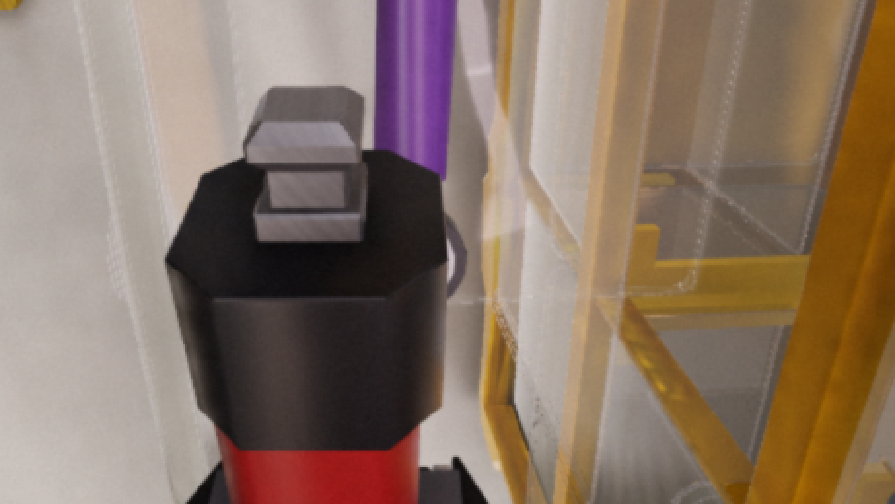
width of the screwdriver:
2 centimetres
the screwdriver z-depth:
6 centimetres
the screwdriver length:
3 centimetres
